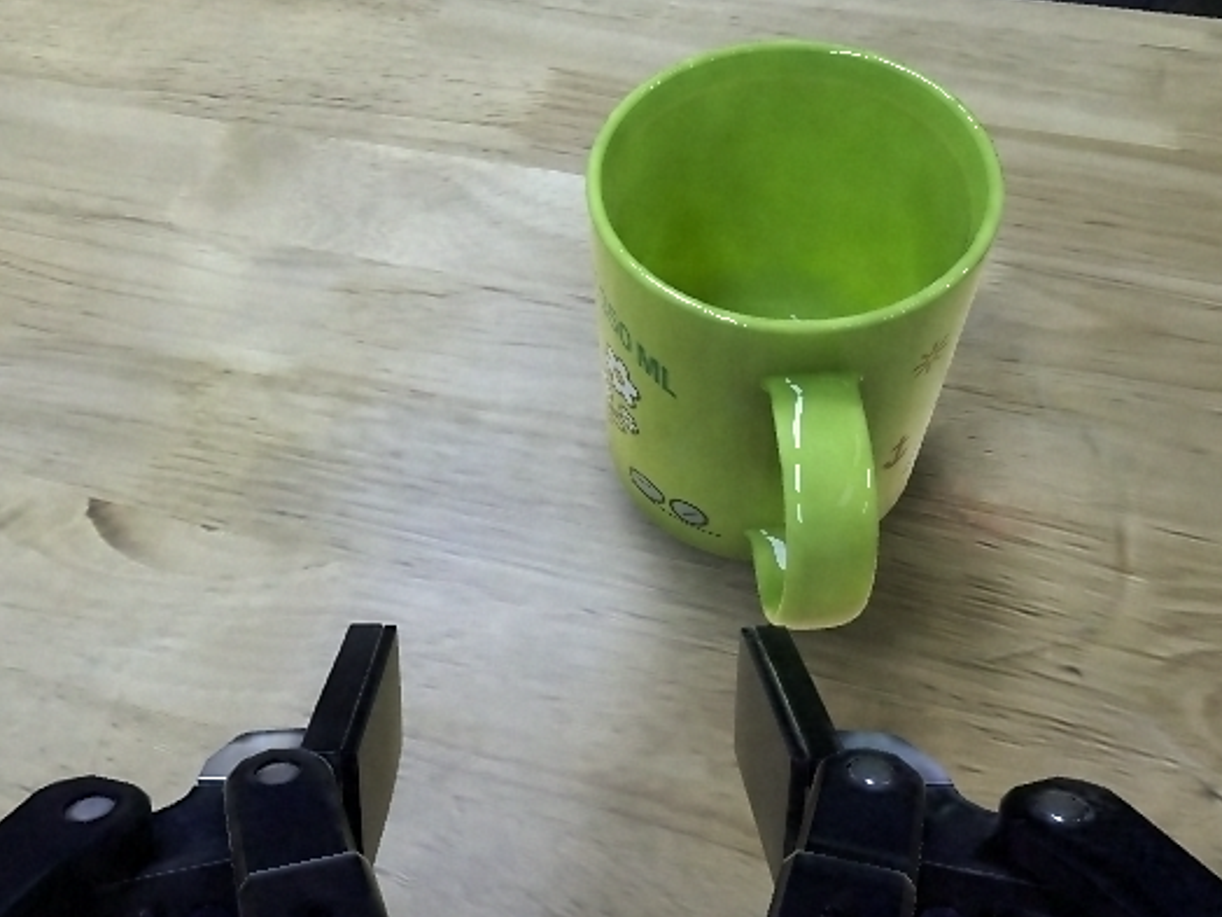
How wide is the green mug near (745, 264), for grasping purposes?
A: 17 cm
B: 35 cm
C: 8 cm
D: 72 cm
C
Give me the longest visible dimension of the green mug near (745, 264).
A: 7 cm
B: 12 cm
B
